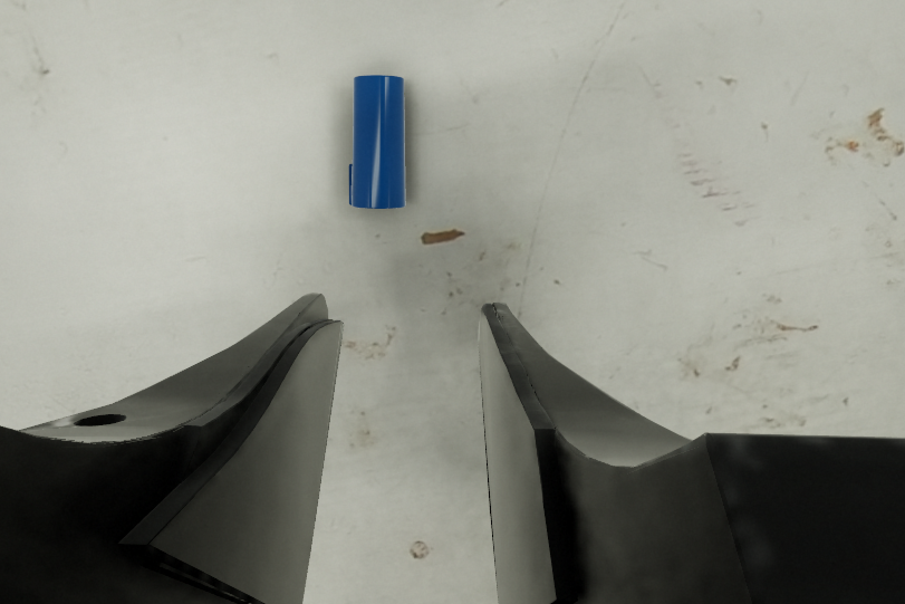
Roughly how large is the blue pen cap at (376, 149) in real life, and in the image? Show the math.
True size ≈ 3.5 cm
Edges: (375, 74), (377, 208)
Size in the image = √((377 − 375)² + (208 − 74)²) = 134 px
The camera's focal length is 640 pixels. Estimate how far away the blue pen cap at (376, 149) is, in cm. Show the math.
Distance from the camera = focal length × true size / size in the image = 640 × 3.5 / 134 = 16.7 cm
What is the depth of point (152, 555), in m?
0.06
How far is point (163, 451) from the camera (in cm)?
6.9
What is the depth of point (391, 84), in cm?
17.2
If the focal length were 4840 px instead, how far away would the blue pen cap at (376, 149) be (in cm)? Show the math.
Distance from the camera = focal length × true size / size in the image = 4840 × 3.5 / 134 = 126.4 cm
